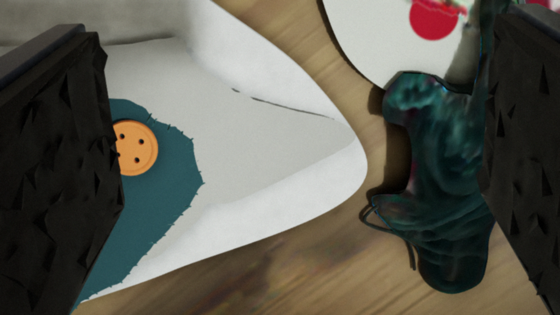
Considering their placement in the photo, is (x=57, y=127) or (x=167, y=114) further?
(x=167, y=114)

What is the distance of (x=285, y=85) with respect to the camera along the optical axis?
16.8 cm

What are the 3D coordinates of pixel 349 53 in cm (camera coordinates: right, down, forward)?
(1.8, -2.7, 16.8)

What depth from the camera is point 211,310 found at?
18.8 cm

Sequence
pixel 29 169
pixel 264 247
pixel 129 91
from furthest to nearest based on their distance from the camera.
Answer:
pixel 264 247, pixel 129 91, pixel 29 169

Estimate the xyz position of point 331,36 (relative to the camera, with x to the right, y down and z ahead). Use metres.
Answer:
(0.013, -0.031, 0.170)

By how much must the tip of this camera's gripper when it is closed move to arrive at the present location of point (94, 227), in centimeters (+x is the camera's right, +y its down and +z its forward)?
(-2.5, 1.4, -0.9)

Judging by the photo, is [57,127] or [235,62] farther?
[235,62]

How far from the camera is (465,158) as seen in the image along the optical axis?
0.16m

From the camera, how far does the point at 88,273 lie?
0.08m

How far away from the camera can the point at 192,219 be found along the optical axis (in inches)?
6.67

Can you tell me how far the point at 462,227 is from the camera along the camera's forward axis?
174 millimetres

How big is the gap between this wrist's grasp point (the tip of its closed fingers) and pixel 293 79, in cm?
8.1

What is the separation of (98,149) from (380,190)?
109 millimetres

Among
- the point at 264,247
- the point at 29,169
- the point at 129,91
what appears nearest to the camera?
the point at 29,169

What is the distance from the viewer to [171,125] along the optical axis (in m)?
0.16

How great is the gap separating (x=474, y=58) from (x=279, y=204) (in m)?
0.06

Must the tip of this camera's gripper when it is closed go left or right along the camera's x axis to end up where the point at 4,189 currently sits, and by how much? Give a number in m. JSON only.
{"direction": "left", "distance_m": 0.026}

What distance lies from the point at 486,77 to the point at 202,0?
0.236ft

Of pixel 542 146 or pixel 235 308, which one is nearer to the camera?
pixel 542 146

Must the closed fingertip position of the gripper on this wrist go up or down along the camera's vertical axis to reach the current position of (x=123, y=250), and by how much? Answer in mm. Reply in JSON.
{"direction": "down", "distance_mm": 30}

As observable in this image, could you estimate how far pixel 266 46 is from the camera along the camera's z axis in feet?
0.54

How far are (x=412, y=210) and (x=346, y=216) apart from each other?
0.02m

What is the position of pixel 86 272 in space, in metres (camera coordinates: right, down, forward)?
(-0.022, 0.013, 0.076)

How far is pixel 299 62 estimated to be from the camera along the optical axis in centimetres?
17.1

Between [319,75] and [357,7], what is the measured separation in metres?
0.02

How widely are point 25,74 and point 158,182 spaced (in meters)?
0.10
